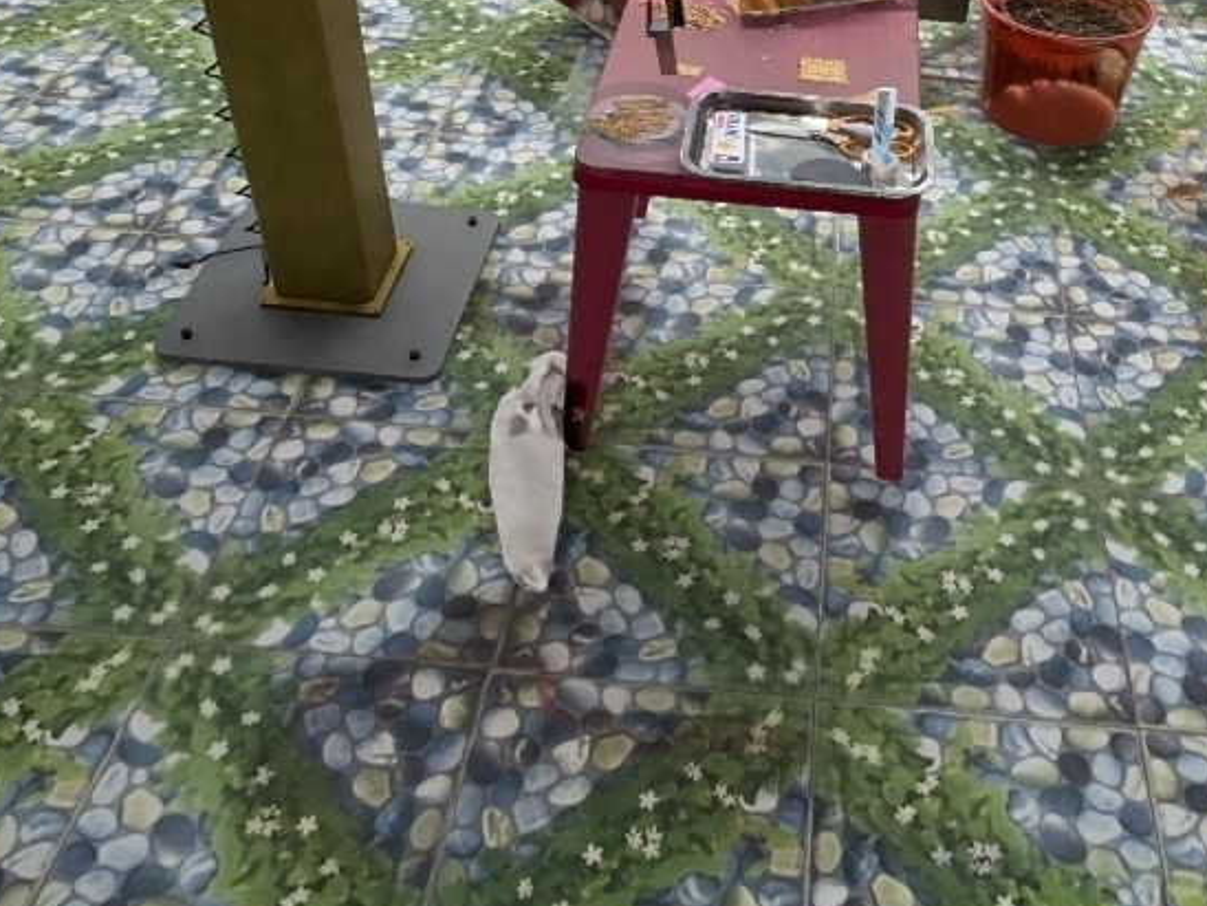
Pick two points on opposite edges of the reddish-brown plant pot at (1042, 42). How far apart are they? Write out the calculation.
Physical size ~ 30.7 cm
Edge pixels: (985, 41), (1143, 41)
Size in pixels = 1143 - 985 = 158 px
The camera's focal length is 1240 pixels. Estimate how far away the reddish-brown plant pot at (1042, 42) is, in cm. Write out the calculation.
Depth = focal length * physical size / size in pixels = 1240 * 30.7 / 158 = 240.9 cm
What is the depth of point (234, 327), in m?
1.948
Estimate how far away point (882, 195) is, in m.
1.478
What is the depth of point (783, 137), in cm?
157.7
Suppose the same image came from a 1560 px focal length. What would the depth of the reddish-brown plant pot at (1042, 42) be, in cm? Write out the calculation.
Depth = focal length * physical size / size in pixels = 1560 * 30.7 / 158 = 303.1 cm
